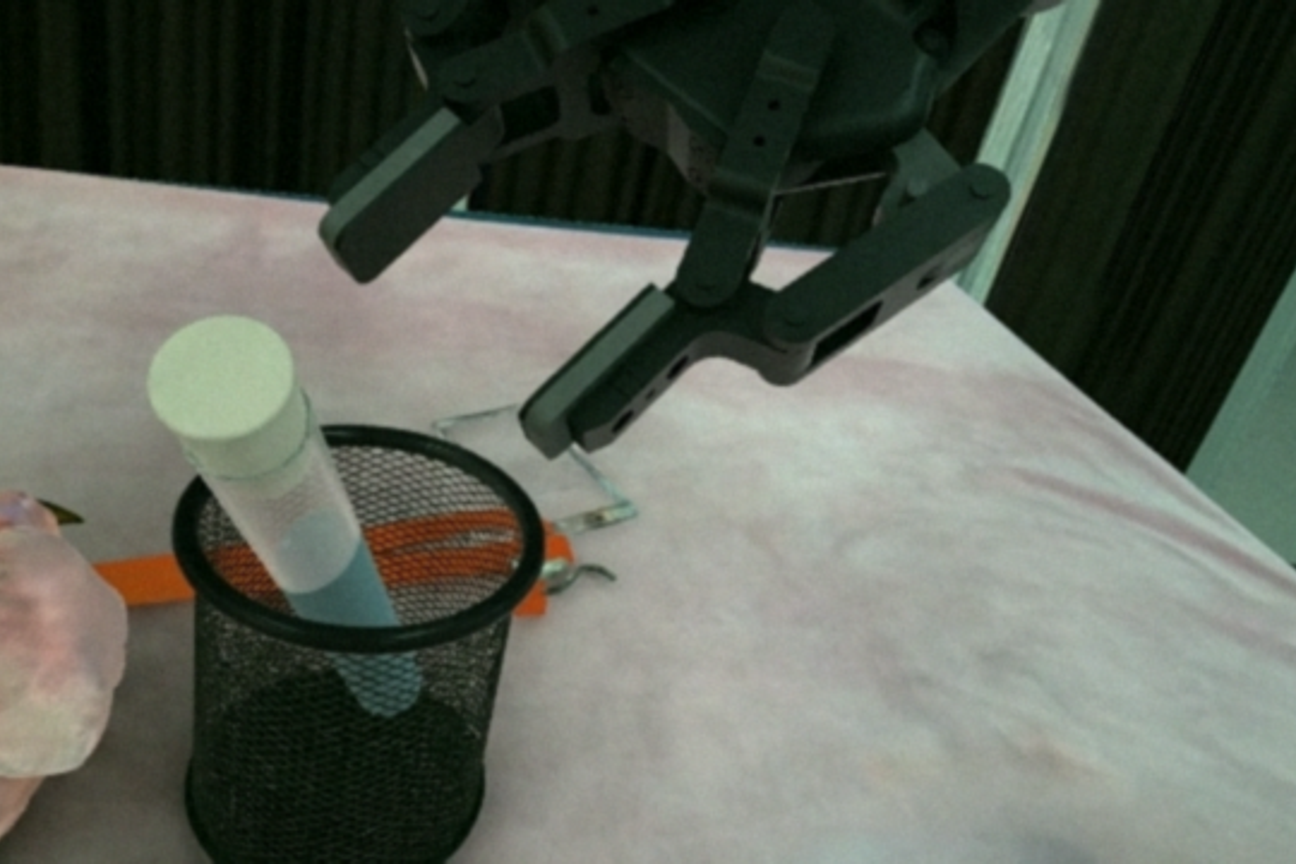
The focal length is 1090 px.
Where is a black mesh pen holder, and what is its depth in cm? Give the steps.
Position in the image: (224, 831)
Opposite edges: (195, 644), (506, 644)
Apparent size = 506 - 195 = 311 px
Actual size ≈ 7.5 cm
Depth = focal length · actual size / apparent size = 1090 · 7.5 / 311 = 26.3 cm
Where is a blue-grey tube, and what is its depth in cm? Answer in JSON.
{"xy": [318, 522], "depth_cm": 19.1}
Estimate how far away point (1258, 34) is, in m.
1.025
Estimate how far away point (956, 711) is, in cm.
40.4
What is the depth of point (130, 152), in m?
0.908
